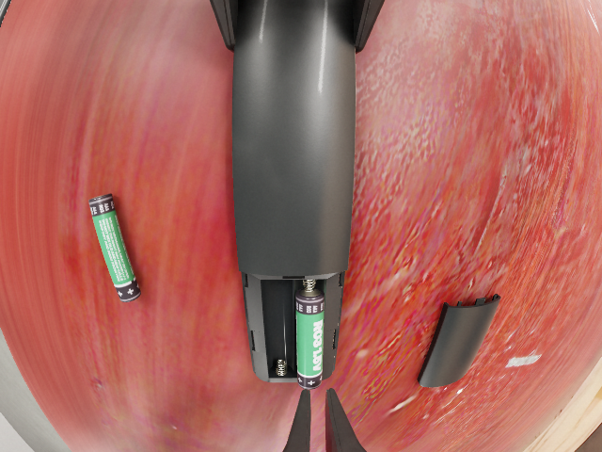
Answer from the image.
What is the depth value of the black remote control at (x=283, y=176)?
approx. 7.2 centimetres
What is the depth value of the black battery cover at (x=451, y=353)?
approx. 10.6 centimetres
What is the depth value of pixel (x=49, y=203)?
approx. 8.1 centimetres
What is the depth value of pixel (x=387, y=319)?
approx. 10.5 centimetres
